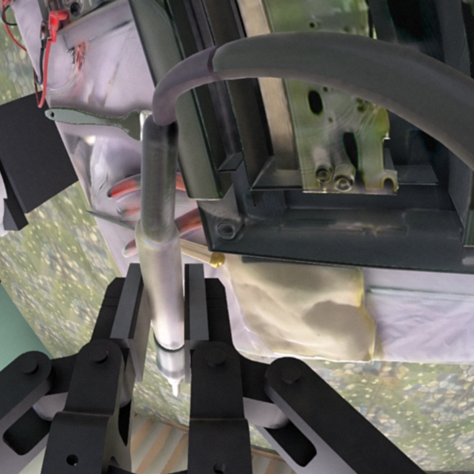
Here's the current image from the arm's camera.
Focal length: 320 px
What distance along the pointing axis separates the jaws from the paint brush at pixel 72,113? Reply in plain English.

17.1cm.

gripper axis vs the paint brush at pixel 72,113: inside 4cm? Write 1 for yes and 0 for no.

0

